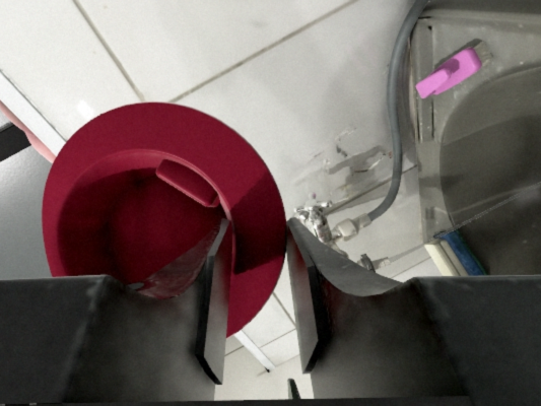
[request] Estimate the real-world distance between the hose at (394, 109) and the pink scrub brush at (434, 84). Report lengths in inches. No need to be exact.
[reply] ~4 inches
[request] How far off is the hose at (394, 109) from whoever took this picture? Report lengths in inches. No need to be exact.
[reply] ~19 inches
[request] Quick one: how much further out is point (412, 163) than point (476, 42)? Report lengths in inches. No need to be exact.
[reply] ~8 inches
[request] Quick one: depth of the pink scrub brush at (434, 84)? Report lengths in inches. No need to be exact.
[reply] ~15 inches
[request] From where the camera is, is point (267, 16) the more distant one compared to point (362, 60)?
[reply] No
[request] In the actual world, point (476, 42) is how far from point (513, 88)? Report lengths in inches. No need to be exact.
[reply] ~5 inches
